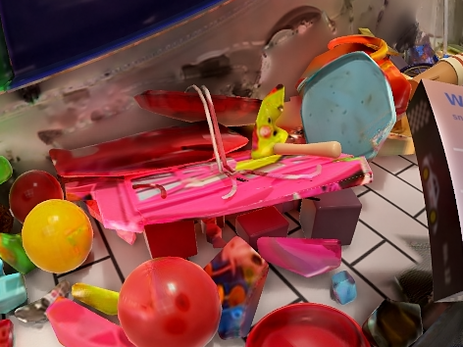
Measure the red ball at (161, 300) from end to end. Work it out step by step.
Physical size ≈ 6.2 cm
Endpoints: (132, 271), (205, 344)
Size in the image = sqrt((205 - 132)^2 + (344 - 271)^2) = 103 px
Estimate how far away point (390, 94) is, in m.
0.26
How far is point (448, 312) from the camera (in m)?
0.17
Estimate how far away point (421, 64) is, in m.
0.47
